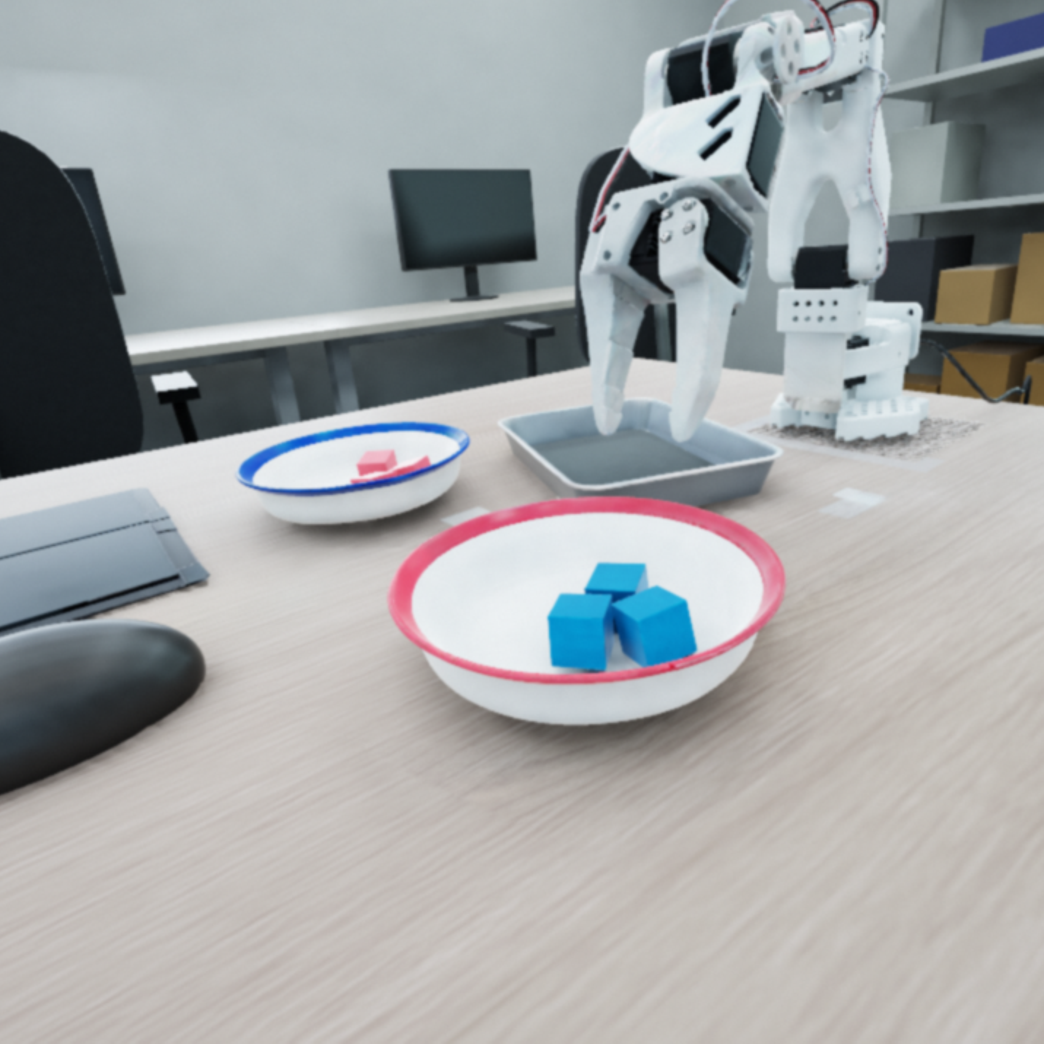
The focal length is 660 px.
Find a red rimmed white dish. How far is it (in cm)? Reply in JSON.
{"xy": [486, 597], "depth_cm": 28.2}
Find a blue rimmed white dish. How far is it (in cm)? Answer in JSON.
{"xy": [320, 492], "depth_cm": 35.8}
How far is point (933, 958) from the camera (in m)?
0.140
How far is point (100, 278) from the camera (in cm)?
103.7
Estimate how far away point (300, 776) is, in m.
0.205
